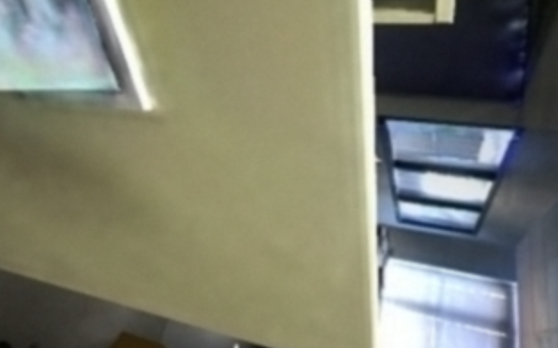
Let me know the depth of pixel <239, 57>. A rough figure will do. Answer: 4 inches
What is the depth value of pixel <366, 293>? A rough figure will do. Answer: 6 inches
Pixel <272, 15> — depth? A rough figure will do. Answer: 3 inches
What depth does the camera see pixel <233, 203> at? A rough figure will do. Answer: 5 inches
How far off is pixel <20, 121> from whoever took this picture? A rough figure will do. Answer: 6 inches
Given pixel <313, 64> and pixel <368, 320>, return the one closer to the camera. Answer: Pixel <313, 64>
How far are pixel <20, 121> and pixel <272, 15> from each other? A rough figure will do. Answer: 5 inches
